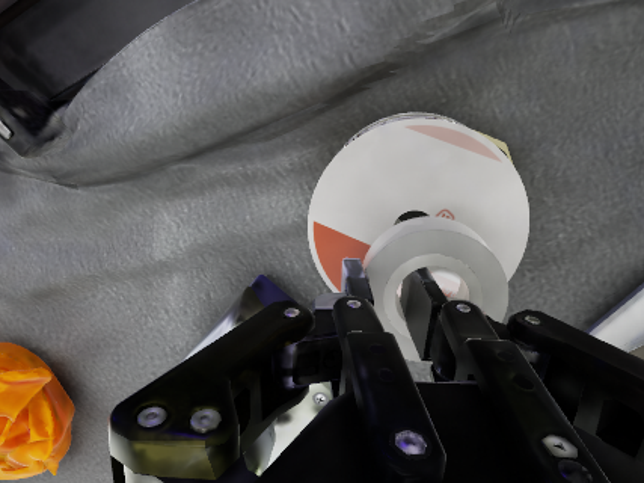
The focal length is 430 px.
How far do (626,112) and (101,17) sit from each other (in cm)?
27.4

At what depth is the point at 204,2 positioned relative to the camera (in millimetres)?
203

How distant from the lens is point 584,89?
0.216 meters

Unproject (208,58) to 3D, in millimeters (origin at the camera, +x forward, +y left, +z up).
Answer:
(211, 55, 89)

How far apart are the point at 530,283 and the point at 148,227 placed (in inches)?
8.99

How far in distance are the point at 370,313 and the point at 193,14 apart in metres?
0.170

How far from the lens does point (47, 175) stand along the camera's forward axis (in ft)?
0.831

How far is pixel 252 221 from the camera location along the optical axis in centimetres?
25.2

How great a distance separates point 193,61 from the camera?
211 mm

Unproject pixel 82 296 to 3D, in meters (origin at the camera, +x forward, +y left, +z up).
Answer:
(0.292, 0.161, -0.037)

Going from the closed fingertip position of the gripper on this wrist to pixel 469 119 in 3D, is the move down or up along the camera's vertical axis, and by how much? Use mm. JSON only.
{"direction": "up", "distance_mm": 79}

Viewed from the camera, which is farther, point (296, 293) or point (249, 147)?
point (296, 293)

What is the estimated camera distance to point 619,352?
0.355 ft

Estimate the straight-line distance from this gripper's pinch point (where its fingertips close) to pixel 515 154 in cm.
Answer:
10.9

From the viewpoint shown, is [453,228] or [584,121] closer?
[453,228]

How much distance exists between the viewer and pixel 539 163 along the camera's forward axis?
224mm

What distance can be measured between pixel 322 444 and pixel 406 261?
89 millimetres

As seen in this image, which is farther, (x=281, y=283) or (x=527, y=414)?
(x=281, y=283)

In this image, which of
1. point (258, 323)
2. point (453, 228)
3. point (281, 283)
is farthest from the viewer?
point (281, 283)

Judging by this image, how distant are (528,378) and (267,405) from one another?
2.56 inches

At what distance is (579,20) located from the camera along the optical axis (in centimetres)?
20.2

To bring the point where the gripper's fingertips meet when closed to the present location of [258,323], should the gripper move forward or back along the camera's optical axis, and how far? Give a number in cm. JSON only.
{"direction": "back", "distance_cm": 6.0}

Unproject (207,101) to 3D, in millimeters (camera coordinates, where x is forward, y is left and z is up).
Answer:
(213, 56, 69)

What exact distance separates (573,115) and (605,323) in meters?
0.115

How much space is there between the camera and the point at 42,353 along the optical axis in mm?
312

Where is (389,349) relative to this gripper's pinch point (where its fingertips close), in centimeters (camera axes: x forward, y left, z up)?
(-7.6, 0.9, -0.8)

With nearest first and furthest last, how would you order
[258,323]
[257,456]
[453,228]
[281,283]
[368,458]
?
[368,458], [258,323], [453,228], [257,456], [281,283]
